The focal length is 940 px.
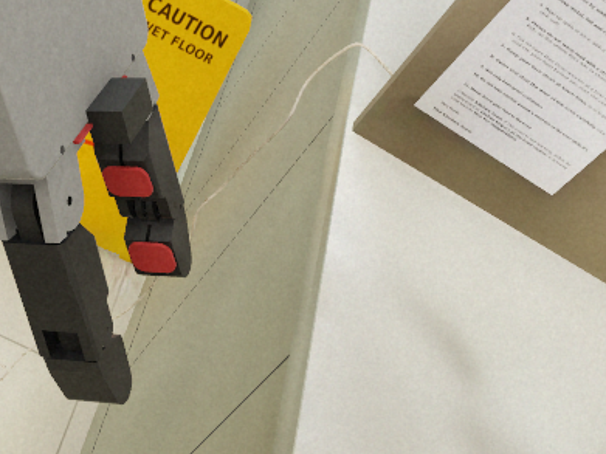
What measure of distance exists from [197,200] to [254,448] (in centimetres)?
108.4

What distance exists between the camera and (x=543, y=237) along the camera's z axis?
1170 millimetres

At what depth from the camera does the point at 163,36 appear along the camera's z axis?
5.707 feet

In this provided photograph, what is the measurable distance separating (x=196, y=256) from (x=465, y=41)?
0.772 metres

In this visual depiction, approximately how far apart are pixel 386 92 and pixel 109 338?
56.2cm

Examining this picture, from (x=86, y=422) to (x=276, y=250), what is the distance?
0.749 m

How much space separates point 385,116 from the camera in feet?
3.561

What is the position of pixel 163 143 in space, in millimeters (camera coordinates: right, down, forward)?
(-99, -59, 666)

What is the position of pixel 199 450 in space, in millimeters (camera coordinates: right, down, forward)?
(-116, 250, 1051)

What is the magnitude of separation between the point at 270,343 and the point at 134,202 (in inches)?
14.18

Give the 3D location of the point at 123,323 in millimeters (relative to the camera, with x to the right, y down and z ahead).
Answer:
(-369, 197, 1929)

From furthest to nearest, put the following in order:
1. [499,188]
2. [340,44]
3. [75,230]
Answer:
[340,44], [499,188], [75,230]

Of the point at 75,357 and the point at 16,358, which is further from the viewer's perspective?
the point at 16,358

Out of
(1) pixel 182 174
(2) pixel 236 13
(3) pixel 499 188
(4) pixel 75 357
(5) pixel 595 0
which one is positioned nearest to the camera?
(4) pixel 75 357

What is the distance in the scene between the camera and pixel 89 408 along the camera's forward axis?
1764mm

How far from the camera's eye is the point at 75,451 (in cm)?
169.3

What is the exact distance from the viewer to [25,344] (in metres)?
1.775

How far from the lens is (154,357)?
1.531 metres

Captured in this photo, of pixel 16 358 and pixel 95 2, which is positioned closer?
pixel 95 2

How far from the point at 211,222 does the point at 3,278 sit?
0.468 metres

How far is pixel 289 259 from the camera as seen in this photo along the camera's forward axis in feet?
3.641

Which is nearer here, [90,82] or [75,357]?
[90,82]

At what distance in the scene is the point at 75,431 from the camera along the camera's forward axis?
171.8 centimetres
